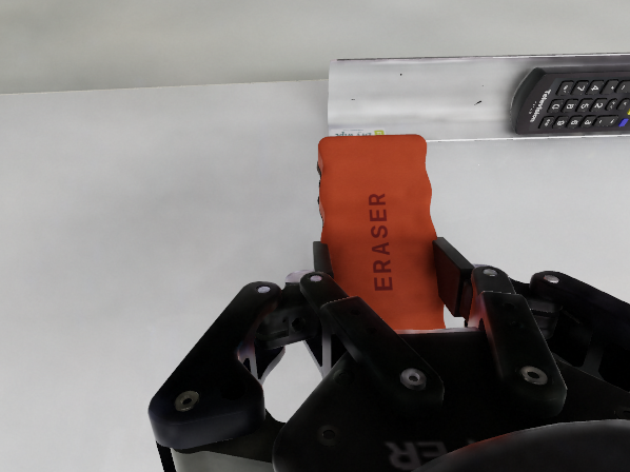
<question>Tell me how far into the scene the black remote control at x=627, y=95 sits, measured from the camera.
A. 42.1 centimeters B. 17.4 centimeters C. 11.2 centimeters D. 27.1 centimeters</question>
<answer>D</answer>
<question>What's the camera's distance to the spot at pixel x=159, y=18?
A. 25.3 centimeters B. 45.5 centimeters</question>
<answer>B</answer>
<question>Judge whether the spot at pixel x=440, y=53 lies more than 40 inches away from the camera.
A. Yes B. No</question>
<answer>B</answer>
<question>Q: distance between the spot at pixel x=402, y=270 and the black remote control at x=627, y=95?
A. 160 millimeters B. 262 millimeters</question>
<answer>B</answer>
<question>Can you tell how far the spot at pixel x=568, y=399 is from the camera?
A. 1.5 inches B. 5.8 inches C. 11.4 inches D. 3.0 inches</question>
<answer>D</answer>
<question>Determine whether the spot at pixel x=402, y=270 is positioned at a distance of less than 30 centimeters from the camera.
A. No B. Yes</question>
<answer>B</answer>
